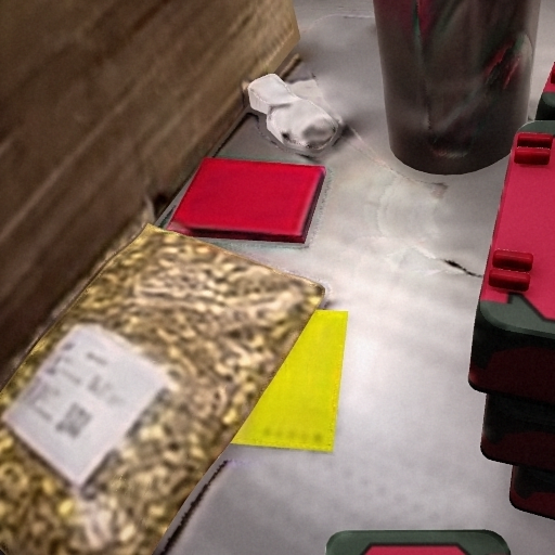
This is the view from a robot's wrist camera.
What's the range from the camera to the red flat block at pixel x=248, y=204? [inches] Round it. 16 in from the camera.
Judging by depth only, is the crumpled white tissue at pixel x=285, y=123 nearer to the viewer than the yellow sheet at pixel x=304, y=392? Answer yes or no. No.
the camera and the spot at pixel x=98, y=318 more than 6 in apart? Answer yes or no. Yes.
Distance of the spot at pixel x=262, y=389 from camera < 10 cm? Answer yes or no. No.
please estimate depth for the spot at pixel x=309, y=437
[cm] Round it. The camera is 29 cm from the spot at pixel x=309, y=437.
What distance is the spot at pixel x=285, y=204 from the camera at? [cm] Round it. Approximately 40 cm.
